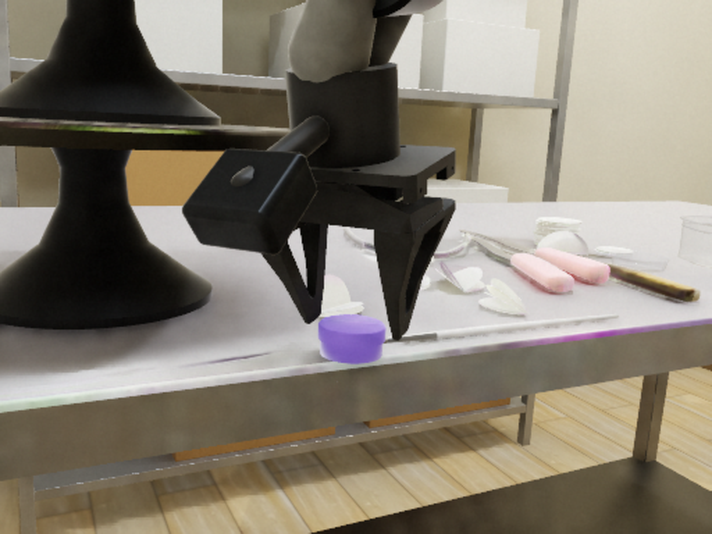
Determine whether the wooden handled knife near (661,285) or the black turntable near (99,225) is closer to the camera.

The black turntable

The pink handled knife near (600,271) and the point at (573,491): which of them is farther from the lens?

The point at (573,491)

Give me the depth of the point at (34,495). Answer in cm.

146.2 cm

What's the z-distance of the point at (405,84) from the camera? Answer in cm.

169.4 cm

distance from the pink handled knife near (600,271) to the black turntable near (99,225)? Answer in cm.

43.3 cm

